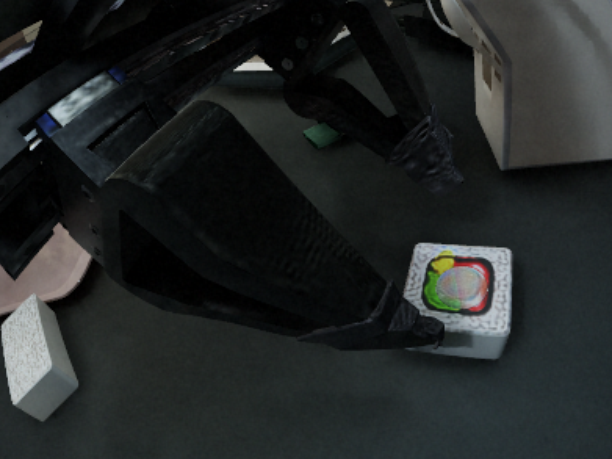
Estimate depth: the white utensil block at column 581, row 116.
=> 5 inches.
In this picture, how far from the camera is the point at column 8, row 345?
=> 6 inches.
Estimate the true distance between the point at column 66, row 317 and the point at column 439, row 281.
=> 9 inches.
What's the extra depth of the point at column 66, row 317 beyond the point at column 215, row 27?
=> 5 inches.
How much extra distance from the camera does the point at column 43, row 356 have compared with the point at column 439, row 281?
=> 1 inch.
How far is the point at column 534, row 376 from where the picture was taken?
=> 4 inches.
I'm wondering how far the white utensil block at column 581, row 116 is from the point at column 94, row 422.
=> 11 inches.
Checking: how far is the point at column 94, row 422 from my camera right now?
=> 5 inches.
